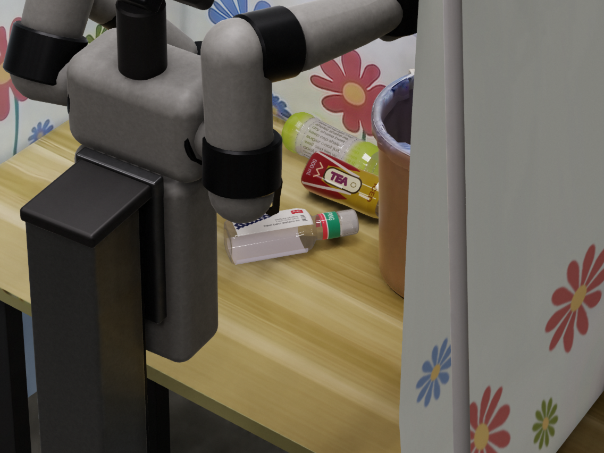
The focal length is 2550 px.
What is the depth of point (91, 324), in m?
3.08
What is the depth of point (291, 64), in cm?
299.6
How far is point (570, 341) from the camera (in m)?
3.41
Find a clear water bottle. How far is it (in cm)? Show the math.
Position in the image: (288, 225)
Edge pixels: (224, 243), (358, 220)
Span in the image = sqrt((358 - 224)^2 + (243 - 220)^2) = 136 px
Real span ≈ 20.2 cm
Depth = focal length * real span / span in the image = 2550 * 20.2 / 136 = 378.8 cm
